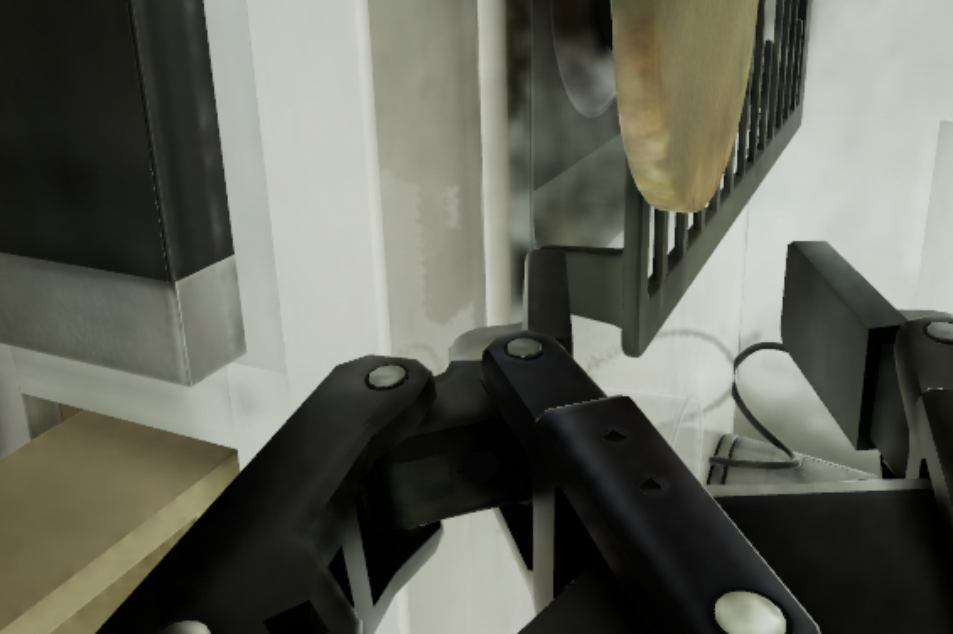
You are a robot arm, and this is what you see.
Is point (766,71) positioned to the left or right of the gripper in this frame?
Right.
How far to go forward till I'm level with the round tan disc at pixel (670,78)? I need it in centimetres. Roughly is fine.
13 centimetres.
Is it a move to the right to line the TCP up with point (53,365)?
No.
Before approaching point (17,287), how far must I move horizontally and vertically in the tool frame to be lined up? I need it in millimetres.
213 millimetres to the left, then 70 millimetres down.
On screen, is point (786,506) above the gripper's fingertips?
No.
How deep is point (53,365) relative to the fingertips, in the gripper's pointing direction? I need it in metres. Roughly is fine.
0.19 metres.
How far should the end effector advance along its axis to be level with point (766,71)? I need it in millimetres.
406 millimetres.
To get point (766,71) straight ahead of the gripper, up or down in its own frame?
Down.
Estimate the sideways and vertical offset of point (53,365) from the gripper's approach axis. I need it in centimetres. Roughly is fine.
23 centimetres to the left, then 12 centimetres down.
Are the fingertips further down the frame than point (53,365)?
No.
